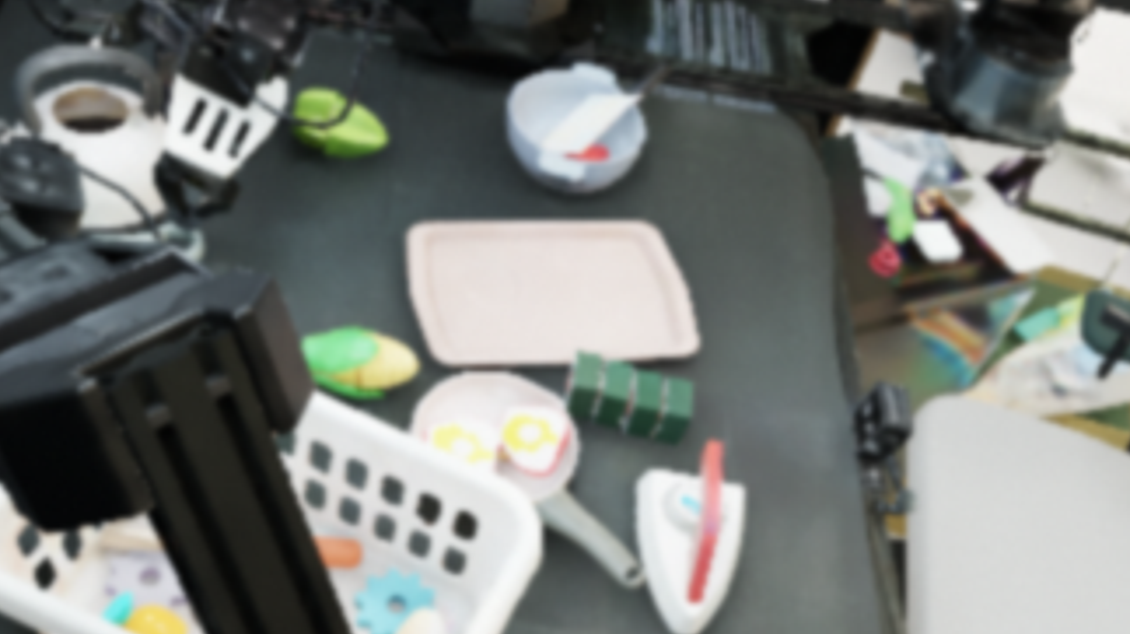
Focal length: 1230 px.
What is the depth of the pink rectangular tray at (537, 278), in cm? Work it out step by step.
Actual size ≈ 22.8 cm
Edge pixels: (409, 292), (688, 292)
Size in pixels = 688 - 409 = 279 px
Distance from the camera = focal length * actual size / size in pixels = 1230 * 22.8 / 279 = 100.5 cm
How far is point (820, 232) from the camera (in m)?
1.11
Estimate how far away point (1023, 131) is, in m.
1.24
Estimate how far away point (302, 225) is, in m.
0.97
